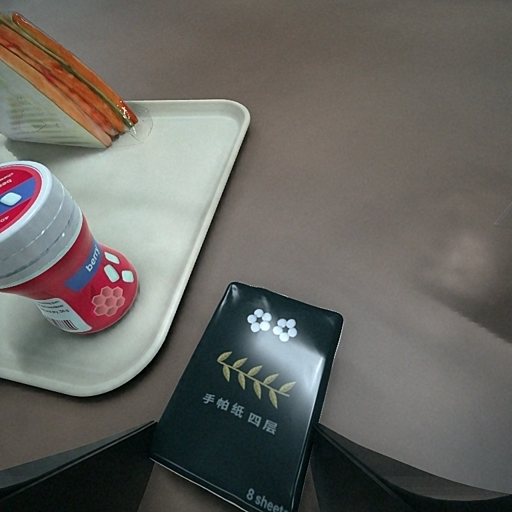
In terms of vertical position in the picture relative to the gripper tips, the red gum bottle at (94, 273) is further up.
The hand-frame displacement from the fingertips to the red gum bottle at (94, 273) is 7.4 cm left, 4.1 cm up and 5.5 cm forward.
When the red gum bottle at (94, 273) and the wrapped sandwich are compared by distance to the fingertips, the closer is the red gum bottle.
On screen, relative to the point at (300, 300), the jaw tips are lower.
